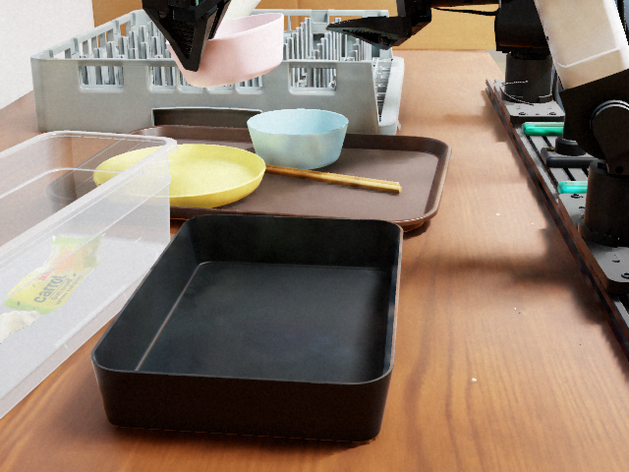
distance between the wooden chopstick located at (313, 176) and the black bin located at (196, 323) ... 34.3 cm.
the wooden chopstick located at (313, 176) distance to camera ... 96.7 cm.
point-to-point distance the blue bowl located at (326, 133)–the spot at (223, 462) ... 53.9 cm.
the blue bowl located at (326, 133) range from camera ... 98.3 cm.
the spot at (232, 441) depth estimate ... 52.8 cm.
which nearer the black bin located at (196, 323) or the spot at (110, 464) ... The spot at (110, 464).
